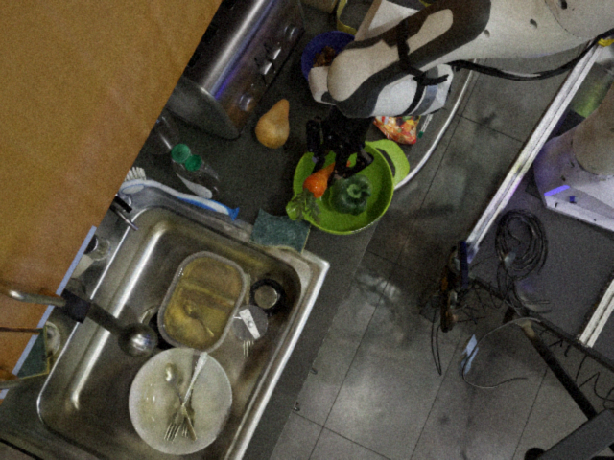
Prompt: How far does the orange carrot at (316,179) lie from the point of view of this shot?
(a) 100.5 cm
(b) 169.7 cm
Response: a

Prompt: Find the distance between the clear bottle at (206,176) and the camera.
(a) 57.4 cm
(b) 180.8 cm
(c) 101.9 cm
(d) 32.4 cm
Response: c

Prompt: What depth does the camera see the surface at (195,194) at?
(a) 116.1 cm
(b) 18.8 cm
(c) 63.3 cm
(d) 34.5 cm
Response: a

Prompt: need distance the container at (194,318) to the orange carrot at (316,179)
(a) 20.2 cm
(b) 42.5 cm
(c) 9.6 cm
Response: b

